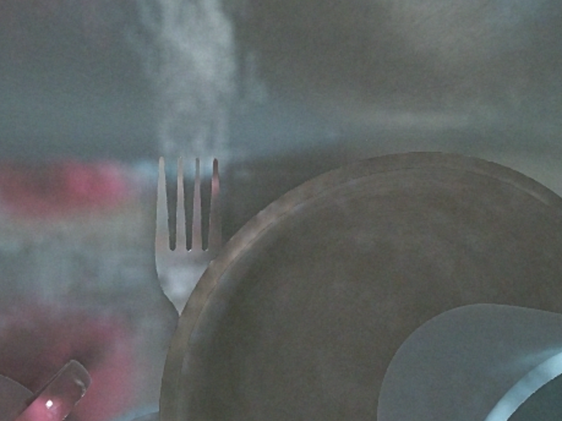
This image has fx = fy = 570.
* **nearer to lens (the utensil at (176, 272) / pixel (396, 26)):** pixel (396, 26)
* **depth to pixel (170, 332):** 0.247 meters
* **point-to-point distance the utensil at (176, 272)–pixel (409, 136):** 0.110 meters
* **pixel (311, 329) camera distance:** 0.246 meters
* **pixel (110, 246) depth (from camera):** 0.242 meters
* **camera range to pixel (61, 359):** 0.242 meters
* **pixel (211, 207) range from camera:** 0.234 meters
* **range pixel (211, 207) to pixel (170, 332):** 0.057 meters
